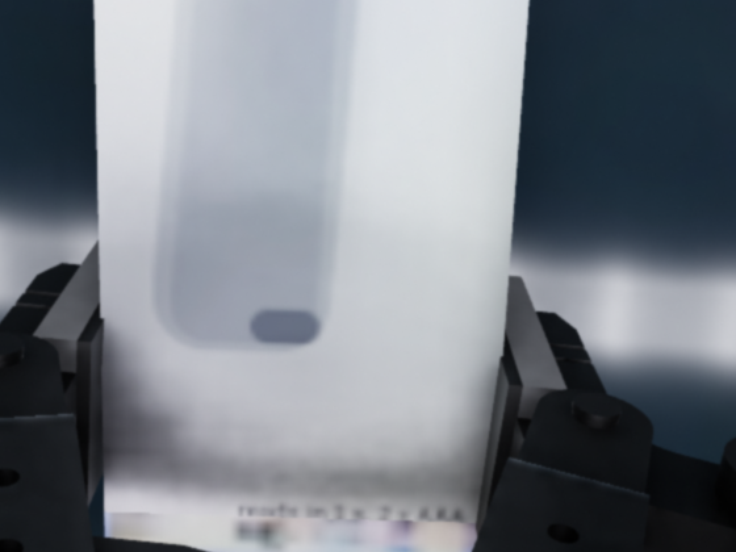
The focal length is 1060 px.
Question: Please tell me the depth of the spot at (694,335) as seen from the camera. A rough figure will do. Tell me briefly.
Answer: Close to 8 inches.

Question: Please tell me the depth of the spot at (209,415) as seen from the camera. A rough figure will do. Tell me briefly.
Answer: Close to 5 inches.

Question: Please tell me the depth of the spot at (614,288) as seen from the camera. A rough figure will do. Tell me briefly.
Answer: Close to 8 inches.

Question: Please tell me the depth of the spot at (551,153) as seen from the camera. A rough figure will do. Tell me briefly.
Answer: Close to 8 inches.

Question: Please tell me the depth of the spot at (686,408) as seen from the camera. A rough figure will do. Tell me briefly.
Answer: Close to 8 inches.

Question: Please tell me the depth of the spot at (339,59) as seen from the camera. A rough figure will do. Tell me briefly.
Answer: Close to 5 inches.

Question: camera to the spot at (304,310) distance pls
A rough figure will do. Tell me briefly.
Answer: The camera is 5 inches from the spot at (304,310).

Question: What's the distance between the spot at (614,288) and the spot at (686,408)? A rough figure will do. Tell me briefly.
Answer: Estimated: 1 inch.

